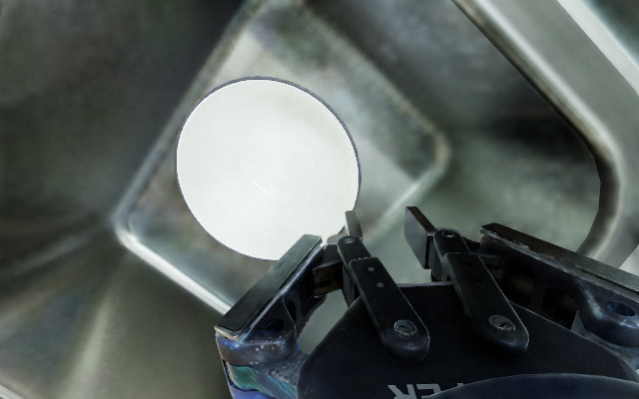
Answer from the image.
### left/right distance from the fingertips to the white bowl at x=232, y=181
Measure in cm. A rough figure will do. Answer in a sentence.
I need to move sideways to line up with the white bowl at x=232, y=181, and the move is 13 cm left.

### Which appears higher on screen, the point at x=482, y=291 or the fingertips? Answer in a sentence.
In the image, the fingertips appear higher than the point at x=482, y=291.

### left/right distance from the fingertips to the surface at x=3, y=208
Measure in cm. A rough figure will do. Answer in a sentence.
I need to move sideways to line up with the surface at x=3, y=208, and the move is 27 cm left.

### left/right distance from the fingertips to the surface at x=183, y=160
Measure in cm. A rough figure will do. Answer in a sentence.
I need to move sideways to line up with the surface at x=183, y=160, and the move is 15 cm left.

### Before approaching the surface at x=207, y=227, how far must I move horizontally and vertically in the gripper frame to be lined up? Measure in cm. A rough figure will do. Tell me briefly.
You'd move 14 cm left and 3 cm down.

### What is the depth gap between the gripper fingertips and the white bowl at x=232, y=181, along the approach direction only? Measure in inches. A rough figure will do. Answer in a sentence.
To be level with the white bowl at x=232, y=181, the gripper must still advance 4 in.

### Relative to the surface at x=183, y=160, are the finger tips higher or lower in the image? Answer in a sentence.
The finger tips are lower in the image.

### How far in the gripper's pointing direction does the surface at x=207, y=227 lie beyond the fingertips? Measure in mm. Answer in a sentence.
Moving straight along its axis, the tool tip reaches the level of the surface at x=207, y=227 after 57 mm.

